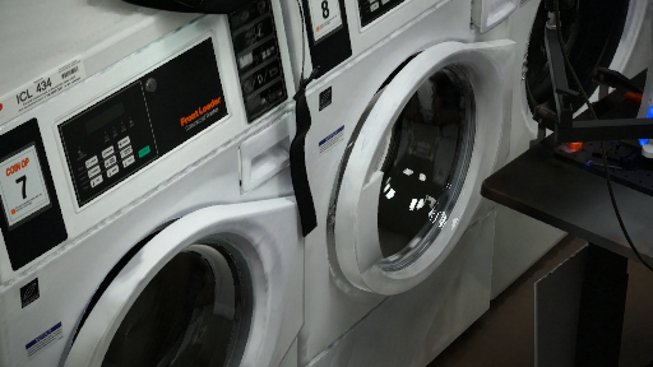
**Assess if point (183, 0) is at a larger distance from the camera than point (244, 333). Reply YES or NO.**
NO

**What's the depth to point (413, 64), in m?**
3.20 m or so.

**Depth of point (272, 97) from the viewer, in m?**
I'd say 2.88 m.

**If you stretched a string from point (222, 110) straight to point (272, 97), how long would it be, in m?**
That's roughly 0.12 m.

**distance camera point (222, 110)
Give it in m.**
About 2.79 m from the camera.

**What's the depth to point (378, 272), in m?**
3.28 m or so.

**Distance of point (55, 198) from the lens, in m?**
Roughly 2.54 m from the viewpoint.

